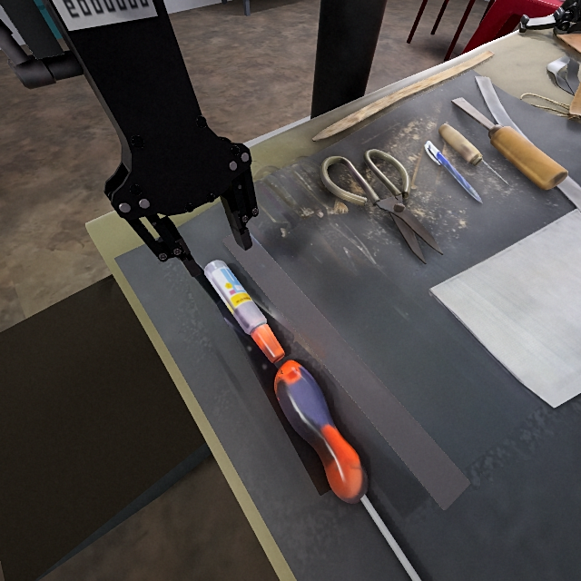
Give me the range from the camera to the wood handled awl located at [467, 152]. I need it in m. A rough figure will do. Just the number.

0.39

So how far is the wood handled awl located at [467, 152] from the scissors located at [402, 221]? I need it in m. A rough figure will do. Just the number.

0.20

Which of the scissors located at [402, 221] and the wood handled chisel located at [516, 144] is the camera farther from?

wood handled chisel

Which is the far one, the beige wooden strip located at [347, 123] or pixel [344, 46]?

pixel [344, 46]

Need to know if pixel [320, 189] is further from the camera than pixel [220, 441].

Yep

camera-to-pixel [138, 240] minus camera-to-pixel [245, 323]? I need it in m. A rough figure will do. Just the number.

0.07

